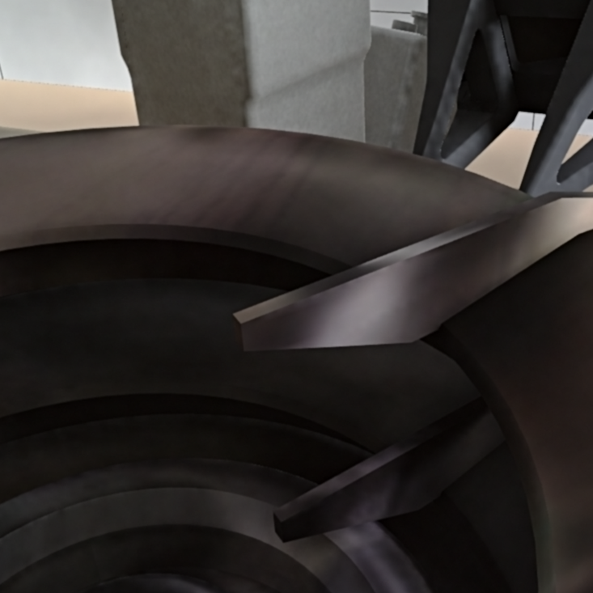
1. How far does the surface at 189,172 lie from the point of view of this shot? I need it in m.
0.218
2. I want to know how far the surface at 290,506 is from the camera. I need it in m.
0.171
3. How far from the camera would you say the surface at 401,127 is? I need it in m.
0.935
4. From the camera's point of view, is the surface at 401,307 or the surface at 328,112 farther away?
surface at 328,112
